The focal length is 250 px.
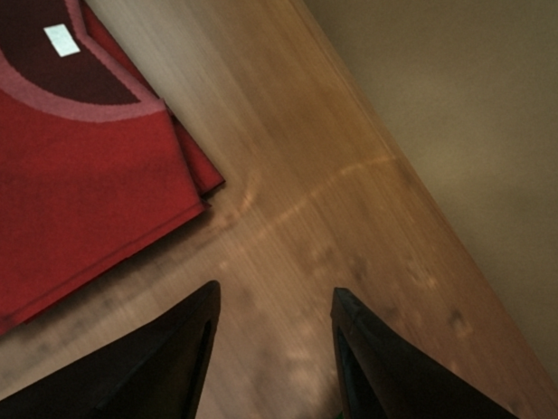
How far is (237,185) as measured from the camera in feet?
0.622

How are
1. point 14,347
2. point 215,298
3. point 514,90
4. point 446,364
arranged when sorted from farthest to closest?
1. point 446,364
2. point 514,90
3. point 14,347
4. point 215,298

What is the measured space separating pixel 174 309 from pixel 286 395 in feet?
0.478

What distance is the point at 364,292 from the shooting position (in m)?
0.202

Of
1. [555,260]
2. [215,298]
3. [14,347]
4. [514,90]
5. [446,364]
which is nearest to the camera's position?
[215,298]

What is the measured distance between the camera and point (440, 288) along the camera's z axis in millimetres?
224

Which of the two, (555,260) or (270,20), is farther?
(270,20)

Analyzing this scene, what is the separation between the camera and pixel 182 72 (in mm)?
195

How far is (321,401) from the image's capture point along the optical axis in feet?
0.576

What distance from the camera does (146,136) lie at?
165 mm

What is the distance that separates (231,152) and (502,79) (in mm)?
186

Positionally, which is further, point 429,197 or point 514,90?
point 429,197

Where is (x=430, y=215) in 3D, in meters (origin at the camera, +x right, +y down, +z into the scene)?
(0.145, 0.006, 0.237)

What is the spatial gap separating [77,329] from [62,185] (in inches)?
3.39

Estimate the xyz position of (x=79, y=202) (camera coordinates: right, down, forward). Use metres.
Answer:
(-0.120, -0.004, 0.146)

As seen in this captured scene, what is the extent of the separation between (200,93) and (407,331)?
0.258 m

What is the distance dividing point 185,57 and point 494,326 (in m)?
0.364

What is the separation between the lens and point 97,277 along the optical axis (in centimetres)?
14.6

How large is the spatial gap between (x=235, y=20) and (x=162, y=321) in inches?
9.82

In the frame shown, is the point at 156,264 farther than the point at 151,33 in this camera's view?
No

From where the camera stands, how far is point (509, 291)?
0.228 meters

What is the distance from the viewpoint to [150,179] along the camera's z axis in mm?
160

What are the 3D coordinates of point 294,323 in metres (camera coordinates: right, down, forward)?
(0.011, 0.084, 0.181)
